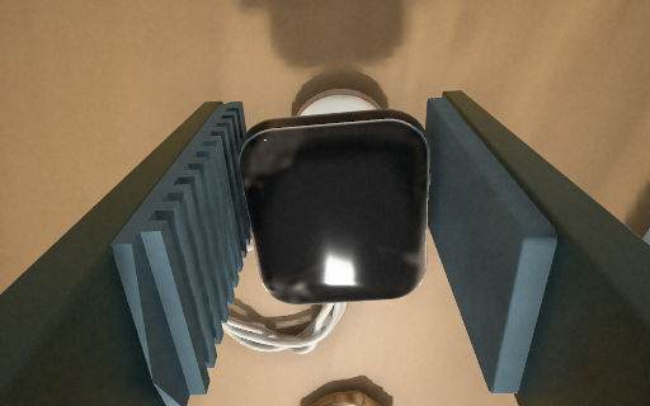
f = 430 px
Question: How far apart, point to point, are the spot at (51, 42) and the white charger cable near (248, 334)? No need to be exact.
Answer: ~0.11 m

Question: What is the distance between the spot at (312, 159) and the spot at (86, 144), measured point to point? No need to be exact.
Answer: ~0.09 m

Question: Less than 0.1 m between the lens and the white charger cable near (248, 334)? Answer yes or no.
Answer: No

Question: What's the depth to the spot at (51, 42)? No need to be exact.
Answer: ~0.12 m

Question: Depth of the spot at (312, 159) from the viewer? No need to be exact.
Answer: ~0.07 m

